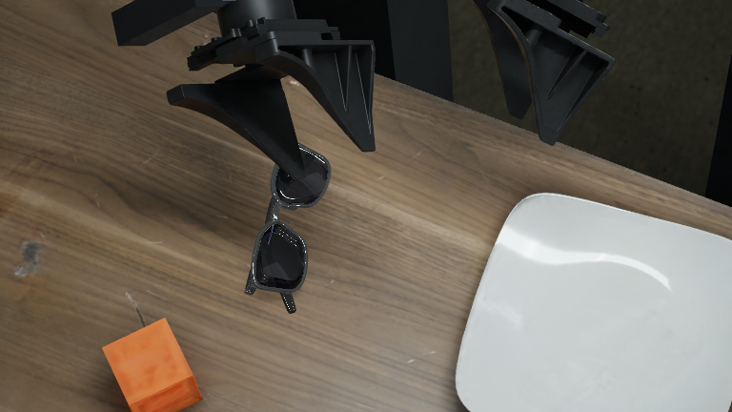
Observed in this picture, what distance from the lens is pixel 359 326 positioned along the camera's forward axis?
1.595m

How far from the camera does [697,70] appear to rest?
266.7cm

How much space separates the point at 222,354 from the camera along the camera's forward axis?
62.69 inches

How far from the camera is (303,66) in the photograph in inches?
55.67

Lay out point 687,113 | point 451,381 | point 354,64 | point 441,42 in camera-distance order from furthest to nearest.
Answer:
point 687,113 → point 441,42 → point 451,381 → point 354,64

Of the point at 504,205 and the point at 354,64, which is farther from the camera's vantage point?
the point at 504,205

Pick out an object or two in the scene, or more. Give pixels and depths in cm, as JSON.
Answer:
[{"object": "orange cube", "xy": [144, 369], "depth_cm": 153.2}, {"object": "dark grey sunglasses", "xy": [283, 262], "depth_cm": 159.7}]

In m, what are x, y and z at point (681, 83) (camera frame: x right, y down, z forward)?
(0.418, -0.162, 2.660)

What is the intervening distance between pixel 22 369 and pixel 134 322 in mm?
96

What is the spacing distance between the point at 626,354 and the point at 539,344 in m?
0.068

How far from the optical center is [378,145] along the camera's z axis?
166.5cm

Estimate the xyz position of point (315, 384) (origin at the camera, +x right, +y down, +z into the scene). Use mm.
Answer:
(-40, 140, 1576)

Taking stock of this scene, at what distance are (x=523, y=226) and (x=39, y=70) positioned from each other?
1.452 feet

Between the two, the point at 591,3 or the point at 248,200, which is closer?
the point at 248,200

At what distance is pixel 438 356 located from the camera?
5.180 feet

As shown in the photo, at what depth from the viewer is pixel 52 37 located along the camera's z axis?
1.733 m

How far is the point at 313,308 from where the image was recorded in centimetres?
160.4

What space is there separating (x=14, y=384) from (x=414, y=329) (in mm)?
320
